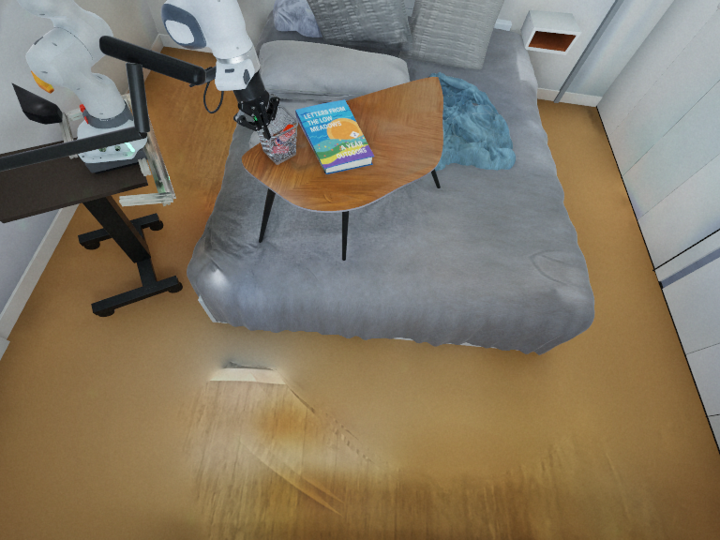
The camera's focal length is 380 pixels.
Question: Estimate the camera's range to the blue colourful book at (335, 146). No need to be exact. Write numbers in words.
Answer: One hundred fifteen centimetres

Question: What distance is the spot at pixel (394, 10) from the camera at? No need to be exact. Write numbers in words.
Answer: Two hundred two centimetres

Question: Give me the depth of the mesh pencil holder at (277, 160). No need to be exact. Write numbers in words.
Answer: One hundred fourteen centimetres

Question: Does the spot at pixel (382, 325) appear closer to the camera than the spot at pixel (389, 153) in this picture? (Y/N)
Answer: N

Question: What's the spatial distance between the mesh pencil holder at (277, 160) and the blue colourful book at (335, 146)? No need to be exact. Write numbers in words.
Answer: Eighteen centimetres

